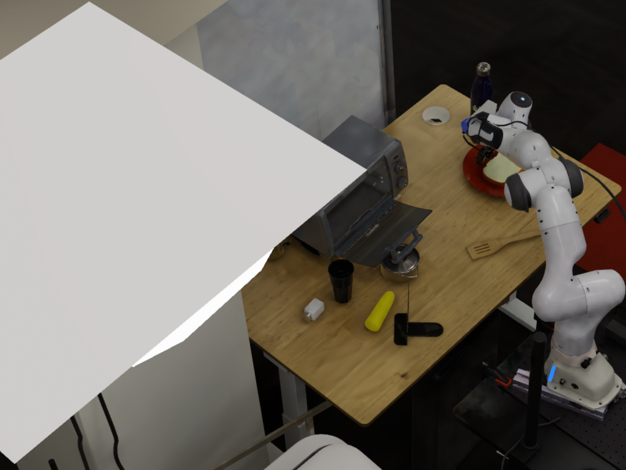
What's the depth of the metal pot seen at 396,276 in this frame? Use a full sentence.
=> The metal pot seen at 396,276 sits 4.16 m from the camera.
I'm wondering how far the black bookend seen at 426,328 is from the wooden spatula seen at 491,248. Use a full sentence.
=> The 3D distance between the wooden spatula seen at 491,248 and the black bookend seen at 426,328 comes to 0.37 m.
Guess how far the spot at 576,284 is from the lens. Use a full sentence.
=> The z-distance from the camera to the spot at 576,284 is 3.70 m.
Are the camera and the black cup seen at 338,280 separated by more than 2 m? True or false?
=> true
